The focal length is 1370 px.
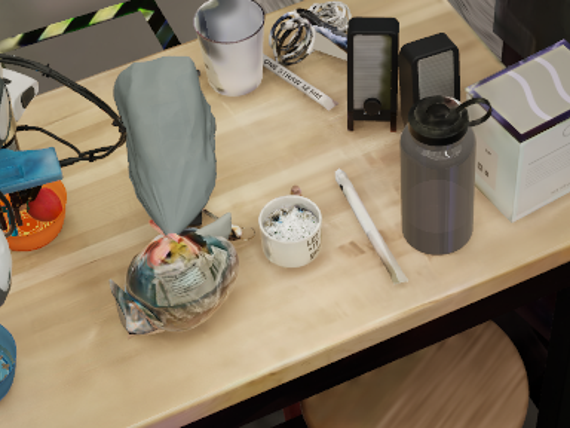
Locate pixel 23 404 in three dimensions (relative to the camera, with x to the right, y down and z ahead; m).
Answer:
(-0.314, 0.228, 1.641)

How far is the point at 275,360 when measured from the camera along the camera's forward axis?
1.665 meters

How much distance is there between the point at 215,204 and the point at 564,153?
460 millimetres

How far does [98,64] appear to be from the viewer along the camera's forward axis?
3.504 meters

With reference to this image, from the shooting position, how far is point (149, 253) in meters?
1.640

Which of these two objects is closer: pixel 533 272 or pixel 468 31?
pixel 533 272

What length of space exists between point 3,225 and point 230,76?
38.3 cm

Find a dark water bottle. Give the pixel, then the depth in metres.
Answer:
[437, 199], 1.675 metres

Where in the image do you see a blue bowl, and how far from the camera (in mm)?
(2, 338), 1674 mm

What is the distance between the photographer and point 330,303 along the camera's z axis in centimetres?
171.7

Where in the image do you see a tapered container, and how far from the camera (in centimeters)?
(221,27), 197.3 centimeters

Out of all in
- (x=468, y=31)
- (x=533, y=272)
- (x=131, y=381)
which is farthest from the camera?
(x=468, y=31)

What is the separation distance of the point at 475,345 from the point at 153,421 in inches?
24.31

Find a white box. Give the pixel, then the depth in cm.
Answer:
[542, 116], 169.2 cm

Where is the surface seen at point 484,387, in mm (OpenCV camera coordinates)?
(290, 251, 2002)

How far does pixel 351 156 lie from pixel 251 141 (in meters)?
0.141

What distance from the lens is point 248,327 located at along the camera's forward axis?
1.699 m

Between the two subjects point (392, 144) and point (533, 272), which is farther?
point (392, 144)

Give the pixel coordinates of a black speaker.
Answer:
(373, 100)

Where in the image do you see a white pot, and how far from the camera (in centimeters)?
(303, 238), 171.4 centimeters

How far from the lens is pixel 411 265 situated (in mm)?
1751

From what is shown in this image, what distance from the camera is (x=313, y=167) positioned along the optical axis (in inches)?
73.68

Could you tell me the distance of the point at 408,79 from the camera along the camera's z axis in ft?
5.867
